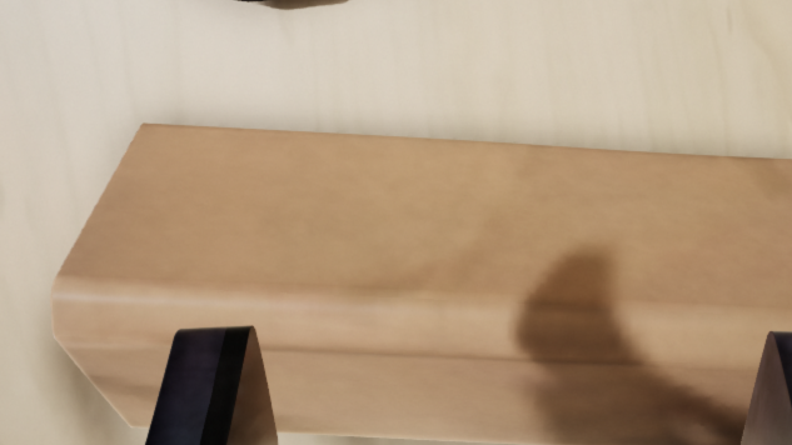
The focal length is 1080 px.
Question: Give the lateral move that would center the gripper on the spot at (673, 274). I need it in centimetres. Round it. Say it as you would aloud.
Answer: Right by four centimetres

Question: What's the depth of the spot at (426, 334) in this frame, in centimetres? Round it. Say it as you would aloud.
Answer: Twenty centimetres

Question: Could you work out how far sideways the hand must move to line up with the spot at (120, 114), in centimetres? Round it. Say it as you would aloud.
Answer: Left by nine centimetres

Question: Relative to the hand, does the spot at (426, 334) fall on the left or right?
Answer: Left

